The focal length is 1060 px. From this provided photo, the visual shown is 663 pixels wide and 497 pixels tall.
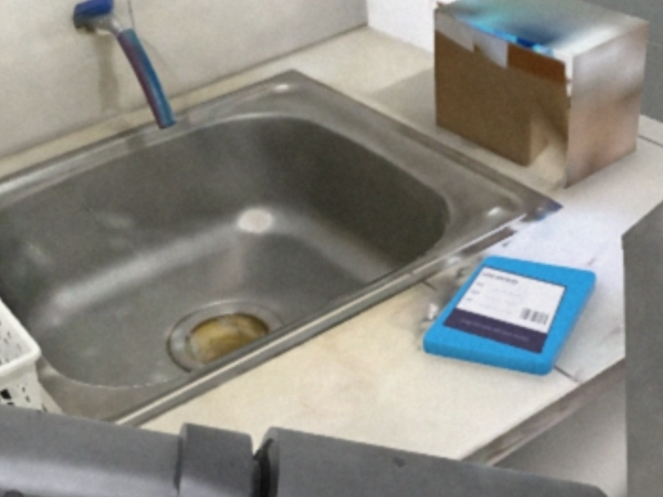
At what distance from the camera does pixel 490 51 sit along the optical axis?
94.7 cm

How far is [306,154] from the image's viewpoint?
3.697 ft

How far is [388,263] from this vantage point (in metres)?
1.06

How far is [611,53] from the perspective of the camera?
90.5 centimetres

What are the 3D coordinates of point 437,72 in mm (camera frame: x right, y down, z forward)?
(101, -167, 1014)

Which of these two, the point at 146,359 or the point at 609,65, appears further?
the point at 146,359

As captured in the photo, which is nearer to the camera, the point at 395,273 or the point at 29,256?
the point at 395,273

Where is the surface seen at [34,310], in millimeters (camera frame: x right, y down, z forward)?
(-295, 62, 1053)

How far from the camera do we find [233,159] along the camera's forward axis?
3.780 feet

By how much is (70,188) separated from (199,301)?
0.565 feet

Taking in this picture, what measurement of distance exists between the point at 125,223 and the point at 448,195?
0.35 metres

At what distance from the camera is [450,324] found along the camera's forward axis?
77.7cm

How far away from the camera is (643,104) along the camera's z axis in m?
1.27

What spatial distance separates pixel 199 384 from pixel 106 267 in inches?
14.97

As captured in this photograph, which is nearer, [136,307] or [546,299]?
[546,299]

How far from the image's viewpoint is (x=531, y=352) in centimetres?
74.4

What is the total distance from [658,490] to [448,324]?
0.44 metres

